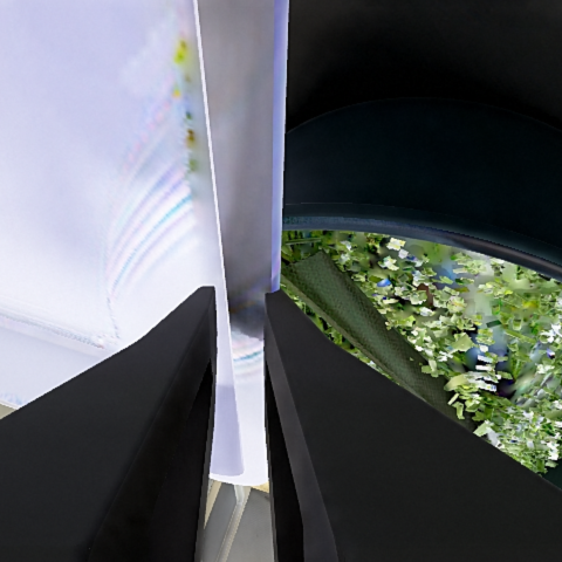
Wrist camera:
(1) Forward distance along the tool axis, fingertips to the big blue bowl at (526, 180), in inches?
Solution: 7.2 in
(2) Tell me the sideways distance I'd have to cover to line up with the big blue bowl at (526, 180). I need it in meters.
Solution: right by 0.143 m
